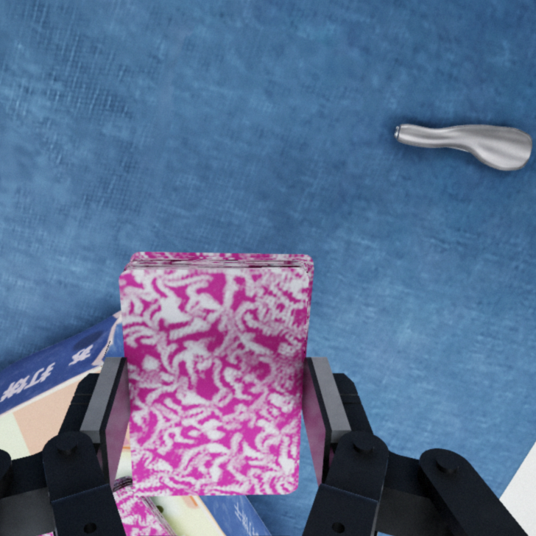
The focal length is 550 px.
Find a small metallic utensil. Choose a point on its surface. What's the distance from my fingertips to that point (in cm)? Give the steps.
Where the fingertips would meet: at (216, 385), depth ≈ 17.7 cm
Small metallic utensil: at (487, 141), depth ≈ 24.3 cm
Ahead = object depth - fingertip depth = 24.3 - 17.7 = 6.6 cm
Right of the fingertips ≈ 11.9 cm
Down from the fingertips ≈ -9.0 cm
Total distance = √(ahead² + right² + down²) = √(6.6² + 11.9² + (-9.0)²) = 16.3 cm
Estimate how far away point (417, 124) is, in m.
0.246
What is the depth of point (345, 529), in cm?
10.6
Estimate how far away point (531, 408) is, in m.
0.294
